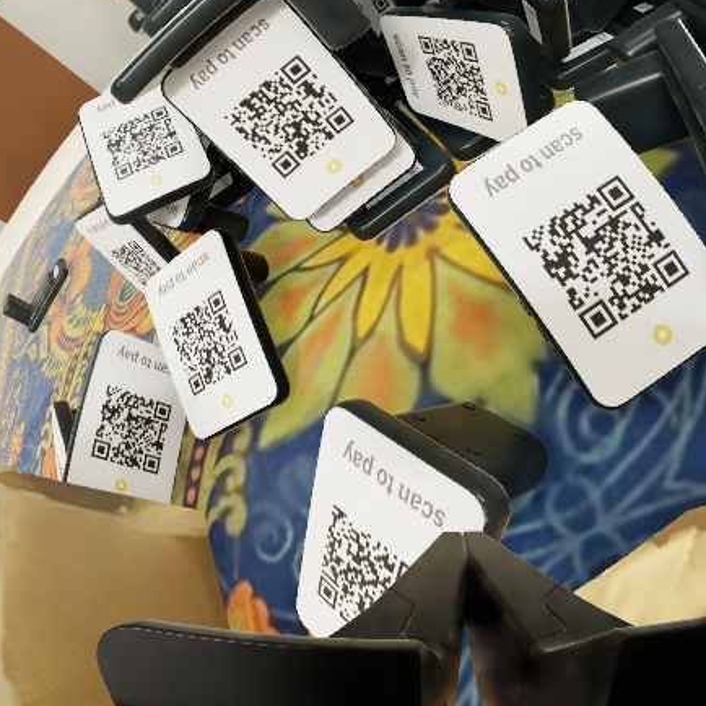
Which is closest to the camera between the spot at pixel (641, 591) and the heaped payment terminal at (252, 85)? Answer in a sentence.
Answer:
Looking at the spot at pixel (641, 591) and the heaped payment terminal at (252, 85), what sits nearer the lens is the spot at pixel (641, 591).
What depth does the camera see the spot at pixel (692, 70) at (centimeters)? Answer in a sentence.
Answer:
Along the camera's viewing axis, the spot at pixel (692, 70) is 18.9cm out.
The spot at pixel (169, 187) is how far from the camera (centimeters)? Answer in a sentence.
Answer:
The distance between the lens and the spot at pixel (169, 187) is 40.6cm.
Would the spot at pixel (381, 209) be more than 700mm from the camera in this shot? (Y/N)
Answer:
N.
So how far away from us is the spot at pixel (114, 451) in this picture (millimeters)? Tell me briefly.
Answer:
The depth of the spot at pixel (114, 451) is 394mm.
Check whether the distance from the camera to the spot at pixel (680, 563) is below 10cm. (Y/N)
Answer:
N.
